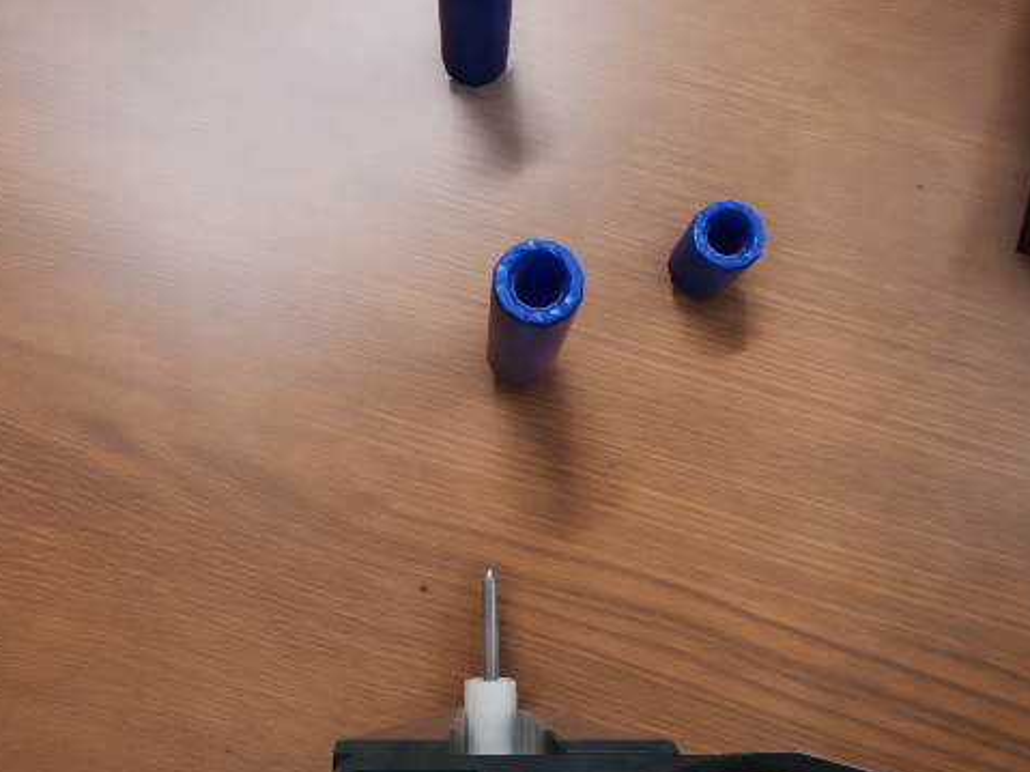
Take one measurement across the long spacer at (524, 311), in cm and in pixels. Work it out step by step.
Actual size ≈ 2.1 cm
Opposite edges: (490, 309), (575, 316)
Apparent size = √((575 - 490)² + (316 - 309)²) = 85 px
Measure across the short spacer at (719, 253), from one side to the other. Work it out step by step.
Actual size ≈ 2.2 cm
Opposite edges: (689, 223), (741, 276)
Apparent size = √((741 - 689)² + (276 - 223)²) = 74 px
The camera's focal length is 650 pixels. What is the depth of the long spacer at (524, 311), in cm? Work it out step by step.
Depth = focal length · actual size / apparent size = 650 · 2.1 / 85 = 16.1 cm
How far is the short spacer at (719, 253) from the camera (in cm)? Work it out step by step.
Depth = focal length · actual size / apparent size = 650 · 2.2 / 74 = 19.3 cm
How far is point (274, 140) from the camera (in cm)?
21.9
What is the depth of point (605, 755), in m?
0.11
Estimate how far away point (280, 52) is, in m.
0.22
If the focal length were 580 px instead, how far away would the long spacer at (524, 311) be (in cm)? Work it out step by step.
Depth = focal length · actual size / apparent size = 580 · 2.1 / 85 = 14.3 cm
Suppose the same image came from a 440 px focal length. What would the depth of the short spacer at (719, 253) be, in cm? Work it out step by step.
Depth = focal length · actual size / apparent size = 440 · 2.2 / 74 = 13.1 cm
